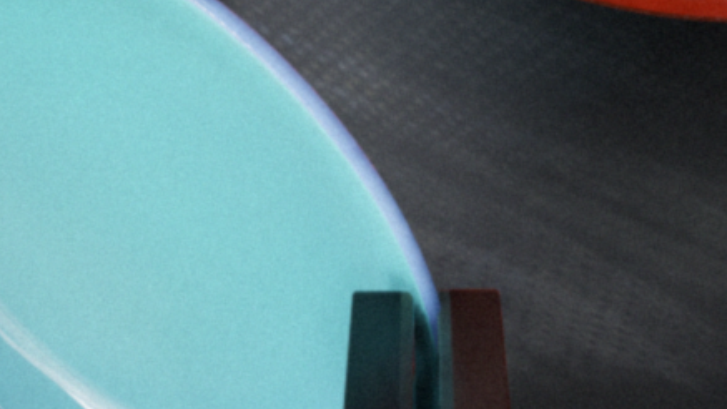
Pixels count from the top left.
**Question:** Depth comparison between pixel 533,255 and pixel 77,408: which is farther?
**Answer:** Pixel 533,255 is the farther one.

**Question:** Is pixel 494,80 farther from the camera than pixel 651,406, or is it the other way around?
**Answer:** Pixel 651,406 is the farther one.

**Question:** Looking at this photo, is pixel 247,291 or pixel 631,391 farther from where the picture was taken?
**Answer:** It's pixel 631,391.

